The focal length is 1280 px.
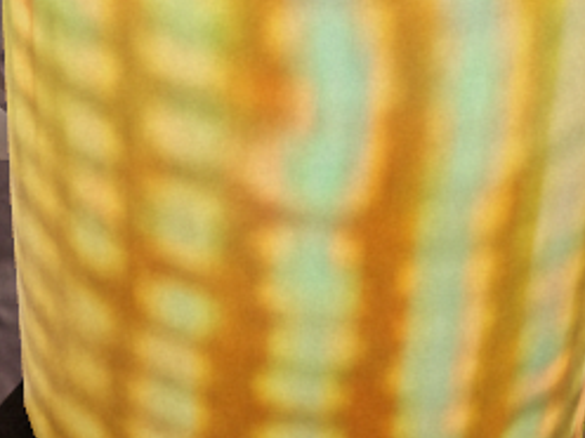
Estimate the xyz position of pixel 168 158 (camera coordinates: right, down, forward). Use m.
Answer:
(-0.008, -0.004, 0.087)

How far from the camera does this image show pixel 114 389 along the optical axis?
10.0 cm

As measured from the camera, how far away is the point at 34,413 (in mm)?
113

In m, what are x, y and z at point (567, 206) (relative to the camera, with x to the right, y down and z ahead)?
(0.019, -0.001, 0.091)

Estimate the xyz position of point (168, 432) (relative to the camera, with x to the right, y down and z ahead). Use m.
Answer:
(-0.009, 0.016, 0.099)

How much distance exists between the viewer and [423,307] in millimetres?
90

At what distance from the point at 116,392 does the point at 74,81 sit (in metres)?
0.03

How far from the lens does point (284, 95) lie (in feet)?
0.27

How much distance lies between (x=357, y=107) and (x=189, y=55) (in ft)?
0.04

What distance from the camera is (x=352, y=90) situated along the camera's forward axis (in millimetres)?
81

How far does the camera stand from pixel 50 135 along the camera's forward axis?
0.307ft

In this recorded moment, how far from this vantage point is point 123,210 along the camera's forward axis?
9.1 centimetres

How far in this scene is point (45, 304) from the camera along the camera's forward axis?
10.3 centimetres

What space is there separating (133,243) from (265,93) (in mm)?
17

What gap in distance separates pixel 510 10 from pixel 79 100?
0.03 metres

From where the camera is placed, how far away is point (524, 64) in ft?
0.27
